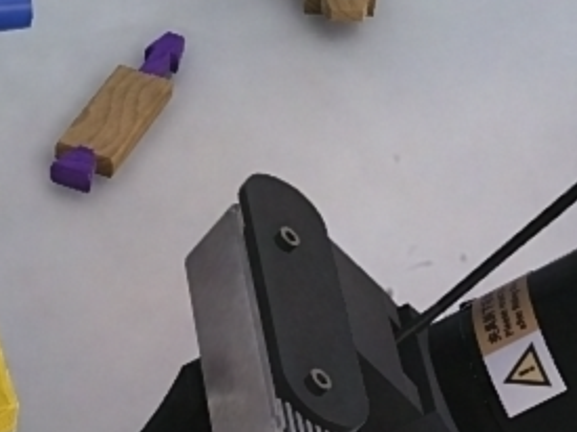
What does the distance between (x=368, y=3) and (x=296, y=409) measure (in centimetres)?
45.0

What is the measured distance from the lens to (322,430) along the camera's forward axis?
1.472ft

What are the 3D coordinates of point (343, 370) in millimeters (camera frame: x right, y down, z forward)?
(12, 35, 463)

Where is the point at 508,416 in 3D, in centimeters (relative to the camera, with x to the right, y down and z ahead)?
(5.4, 4.9, 49.7)

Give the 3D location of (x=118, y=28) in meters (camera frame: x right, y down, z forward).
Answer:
(-0.070, -0.078, 0.857)

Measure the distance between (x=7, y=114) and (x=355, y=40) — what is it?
0.154 meters

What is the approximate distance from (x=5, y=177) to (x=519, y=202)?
19.7cm

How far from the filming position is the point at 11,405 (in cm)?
49.7

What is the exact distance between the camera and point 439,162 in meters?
0.808

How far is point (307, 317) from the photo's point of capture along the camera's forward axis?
0.468m

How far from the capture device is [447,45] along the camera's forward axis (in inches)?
34.26

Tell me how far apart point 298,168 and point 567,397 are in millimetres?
317

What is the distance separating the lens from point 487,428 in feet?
1.638

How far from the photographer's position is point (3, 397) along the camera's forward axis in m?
0.498

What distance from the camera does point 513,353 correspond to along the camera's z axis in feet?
1.636

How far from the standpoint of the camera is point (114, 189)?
77.7 cm
